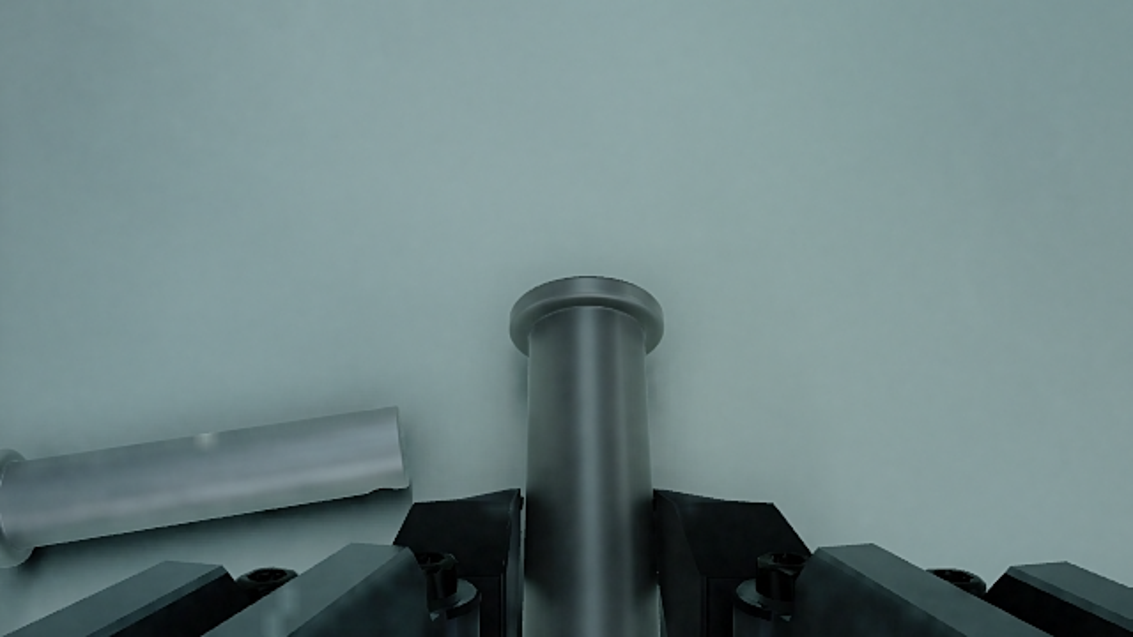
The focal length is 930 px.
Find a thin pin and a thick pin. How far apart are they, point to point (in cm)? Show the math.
Thin pin: at (262, 462), depth: about 14.4 cm
Thick pin: at (565, 505), depth: about 13.3 cm
Offset across the image: about 4.7 cm
Depth offset = 14.4 - 13.3 = 1.1 cm
Total distance = sqrt(offset across the image^2 + depth offset^2) = sqrt(4.7^2 + 1.1^2) = 4.8 cm
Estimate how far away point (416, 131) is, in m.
0.204
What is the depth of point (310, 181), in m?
0.196
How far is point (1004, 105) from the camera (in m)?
0.210
